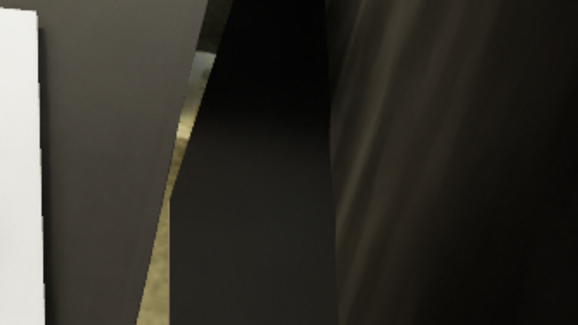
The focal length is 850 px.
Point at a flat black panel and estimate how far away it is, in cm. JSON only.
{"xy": [237, 168], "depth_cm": 172.0}
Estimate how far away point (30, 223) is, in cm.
30.3
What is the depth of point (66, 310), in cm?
28.5
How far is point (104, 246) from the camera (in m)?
0.313
